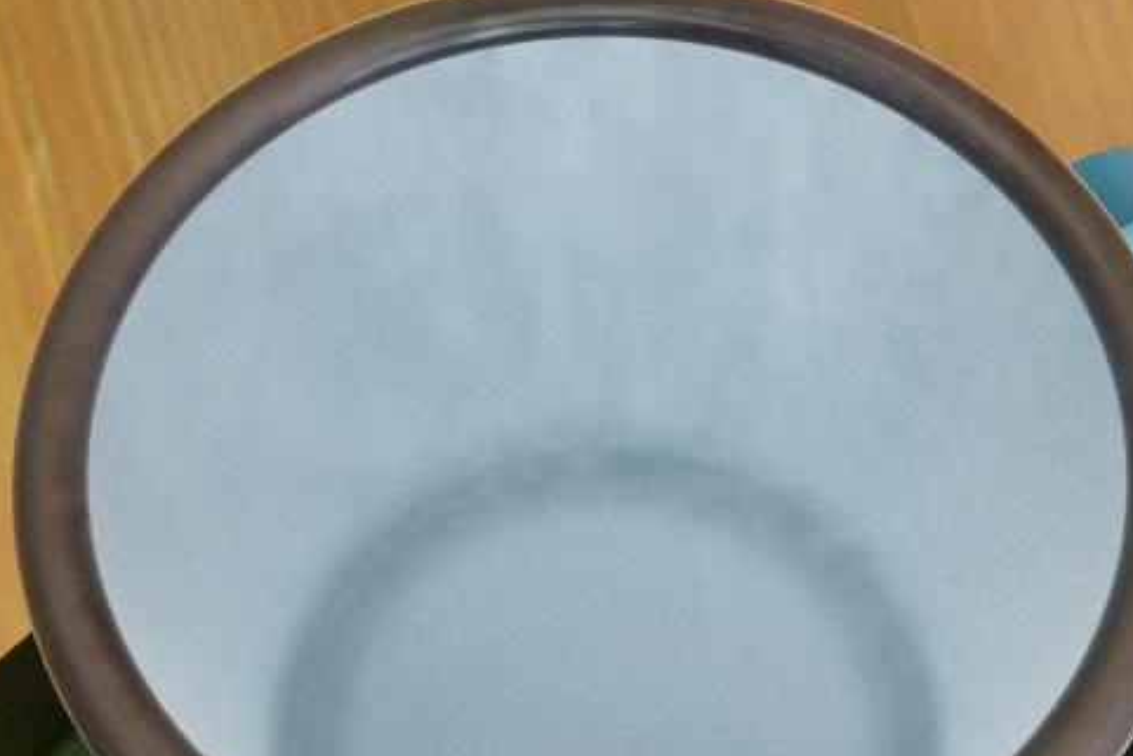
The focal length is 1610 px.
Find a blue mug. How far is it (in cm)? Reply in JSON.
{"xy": [641, 354], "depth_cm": 18.7}
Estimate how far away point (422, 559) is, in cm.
19.9
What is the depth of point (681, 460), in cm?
20.3
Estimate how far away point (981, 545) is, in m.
0.163
